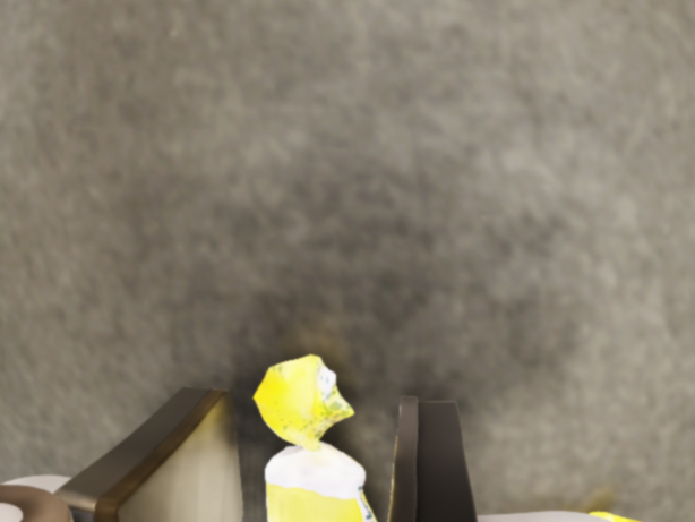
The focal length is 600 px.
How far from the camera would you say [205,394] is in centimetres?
7.4

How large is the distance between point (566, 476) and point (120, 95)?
9.2cm

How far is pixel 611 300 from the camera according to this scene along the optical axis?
83mm

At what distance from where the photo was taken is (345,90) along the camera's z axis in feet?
0.27

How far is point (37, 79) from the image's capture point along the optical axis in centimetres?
8.6

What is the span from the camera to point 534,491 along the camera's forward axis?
3.47 inches

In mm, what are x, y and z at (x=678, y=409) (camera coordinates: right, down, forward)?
(53, 25, 85)

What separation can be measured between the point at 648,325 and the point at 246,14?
0.08 metres

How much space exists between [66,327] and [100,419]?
0.02 meters

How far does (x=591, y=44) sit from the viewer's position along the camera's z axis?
0.08 meters

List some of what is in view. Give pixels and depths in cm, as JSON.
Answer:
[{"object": "yellow sweet", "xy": [336, 515], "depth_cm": 8.0}]

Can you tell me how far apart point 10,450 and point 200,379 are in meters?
0.04

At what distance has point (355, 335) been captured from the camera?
0.09 metres

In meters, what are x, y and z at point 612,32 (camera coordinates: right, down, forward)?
(0.039, -0.034, 0.078)

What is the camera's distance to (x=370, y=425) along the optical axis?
0.09m
